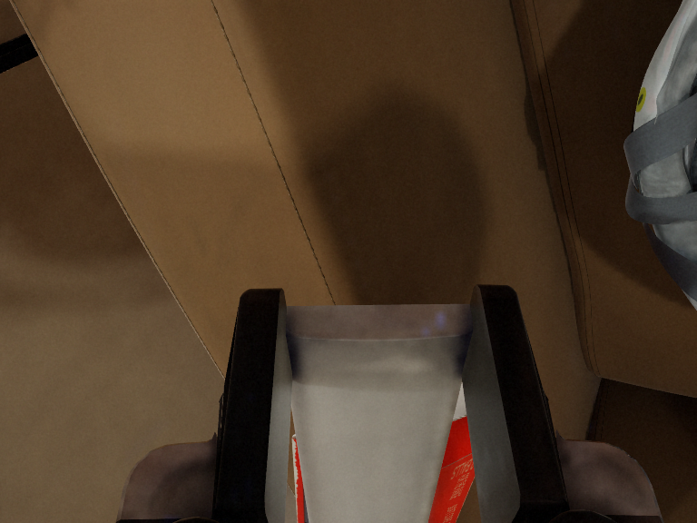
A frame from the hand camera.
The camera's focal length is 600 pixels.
Farther one, the spot at column 328, row 418 or the spot at column 648, row 232? -> The spot at column 648, row 232 is the farther one.
I'd like the distance from the camera to the spot at column 515, row 387. -> That's 8.4 cm.
Distance of the spot at column 533, row 493 from the lens? -> The spot at column 533, row 493 sits about 7.4 cm away.
what depth is the spot at column 220, row 446 at -> The spot at column 220, row 446 sits about 8.0 cm away.
Report the depth value at the spot at column 472, row 426. -> That's 10.0 cm.
For this image, determine the depth of the spot at column 293, row 317. -> About 10.3 cm from the camera.
Using depth, how far is the spot at column 293, row 317 from the spot at column 533, row 493? -> 4.7 cm
